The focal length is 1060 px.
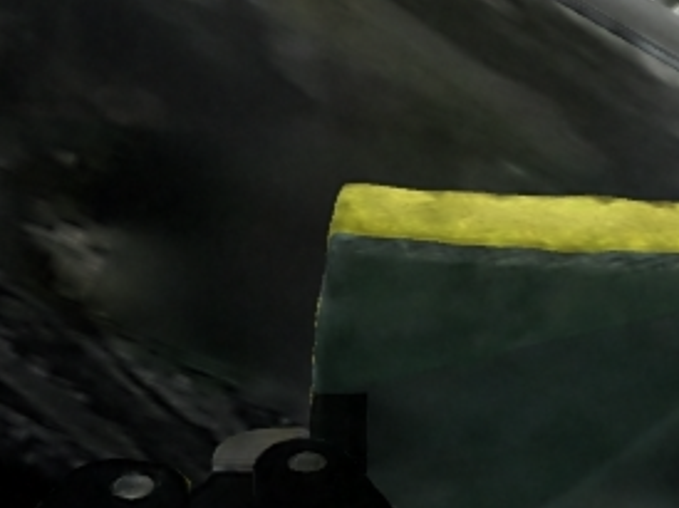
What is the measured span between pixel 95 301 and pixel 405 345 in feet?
0.370

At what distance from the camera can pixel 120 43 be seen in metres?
0.202

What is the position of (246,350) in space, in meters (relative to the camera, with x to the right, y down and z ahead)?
(-0.021, 0.022, 0.241)

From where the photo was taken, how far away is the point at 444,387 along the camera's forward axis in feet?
0.472

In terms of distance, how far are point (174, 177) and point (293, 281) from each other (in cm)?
3.4

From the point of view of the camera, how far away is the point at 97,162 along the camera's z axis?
216 millimetres

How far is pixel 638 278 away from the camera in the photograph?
0.133 meters

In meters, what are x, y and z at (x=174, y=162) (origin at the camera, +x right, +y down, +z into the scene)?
(-0.033, -0.018, 0.215)

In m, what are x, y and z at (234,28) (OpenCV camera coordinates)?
(-0.019, -0.042, 0.199)

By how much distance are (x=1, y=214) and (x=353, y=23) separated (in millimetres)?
84

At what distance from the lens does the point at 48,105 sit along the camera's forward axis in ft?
0.687

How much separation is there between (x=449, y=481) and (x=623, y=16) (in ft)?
0.331

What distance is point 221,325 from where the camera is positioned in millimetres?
237

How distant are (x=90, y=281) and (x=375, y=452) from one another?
0.334 ft

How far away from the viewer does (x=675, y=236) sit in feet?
0.454

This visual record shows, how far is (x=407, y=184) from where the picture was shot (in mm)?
216

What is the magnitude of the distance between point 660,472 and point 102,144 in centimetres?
12.4

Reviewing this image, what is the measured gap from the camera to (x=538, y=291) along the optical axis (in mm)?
134
